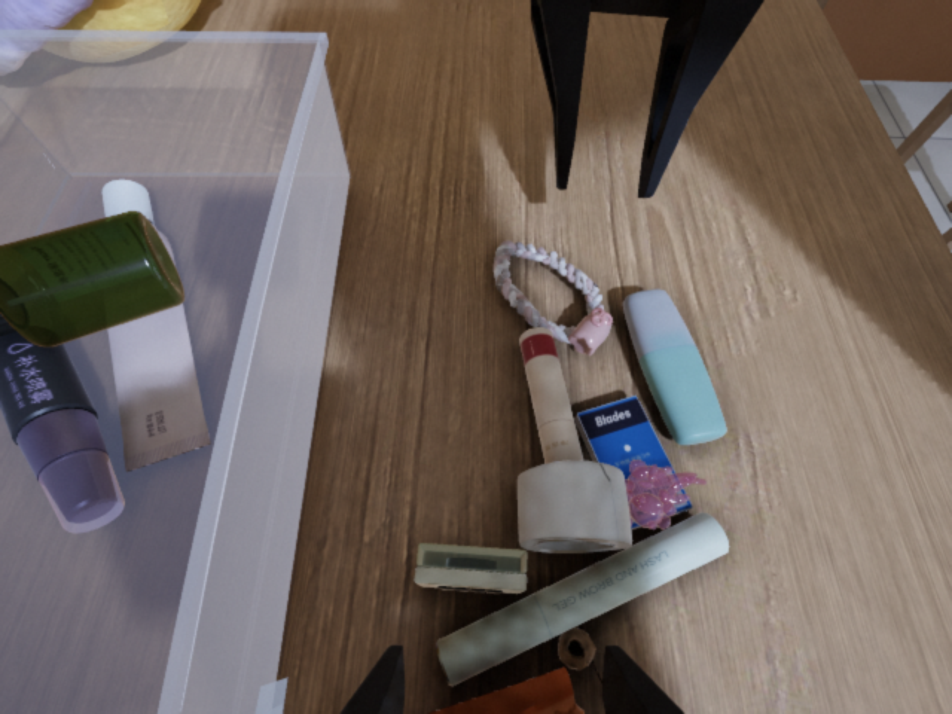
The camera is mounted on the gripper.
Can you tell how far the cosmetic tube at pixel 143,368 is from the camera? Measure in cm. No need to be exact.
22 centimeters

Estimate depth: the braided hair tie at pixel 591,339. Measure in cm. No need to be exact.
22 centimeters

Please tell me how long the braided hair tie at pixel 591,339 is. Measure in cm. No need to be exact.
7 centimeters

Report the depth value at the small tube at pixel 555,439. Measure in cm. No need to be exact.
19 centimeters

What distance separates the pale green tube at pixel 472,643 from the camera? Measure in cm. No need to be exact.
17 centimeters

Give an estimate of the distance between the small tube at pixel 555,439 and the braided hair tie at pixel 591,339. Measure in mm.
52 millimeters

